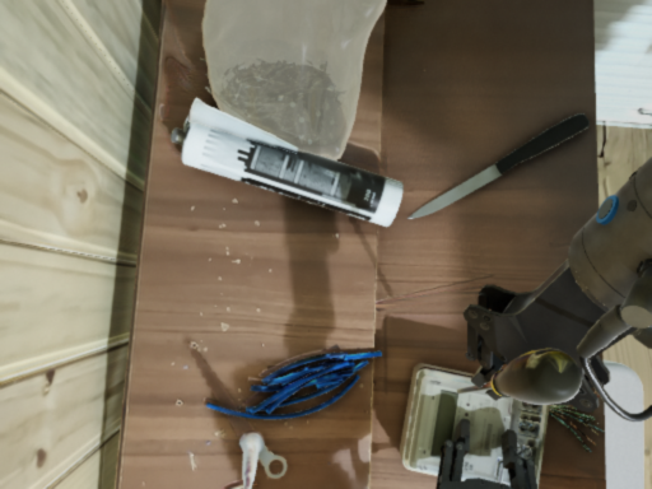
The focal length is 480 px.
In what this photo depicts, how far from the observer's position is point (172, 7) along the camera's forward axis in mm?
524

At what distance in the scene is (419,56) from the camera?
1.878 feet

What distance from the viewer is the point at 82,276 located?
0.45 m

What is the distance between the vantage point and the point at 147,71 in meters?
0.60

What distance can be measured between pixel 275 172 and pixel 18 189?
219mm

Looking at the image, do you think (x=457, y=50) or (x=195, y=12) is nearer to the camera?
(x=195, y=12)

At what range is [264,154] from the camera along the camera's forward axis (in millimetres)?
471

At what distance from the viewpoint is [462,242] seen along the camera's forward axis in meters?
0.54

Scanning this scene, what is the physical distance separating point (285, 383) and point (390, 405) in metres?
0.12

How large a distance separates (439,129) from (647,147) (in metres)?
1.33

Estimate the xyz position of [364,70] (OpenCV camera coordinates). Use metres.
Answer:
(0.045, -0.202, 0.555)

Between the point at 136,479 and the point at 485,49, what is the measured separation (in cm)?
60.6

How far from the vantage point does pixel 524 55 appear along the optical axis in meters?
0.56

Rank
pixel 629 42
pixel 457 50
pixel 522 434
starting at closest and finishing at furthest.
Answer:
1. pixel 522 434
2. pixel 457 50
3. pixel 629 42

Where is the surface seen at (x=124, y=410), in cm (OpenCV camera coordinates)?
(-20.0, 16.5, 47.2)

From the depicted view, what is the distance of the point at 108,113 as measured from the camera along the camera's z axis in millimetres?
486

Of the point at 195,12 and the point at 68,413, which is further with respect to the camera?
the point at 195,12
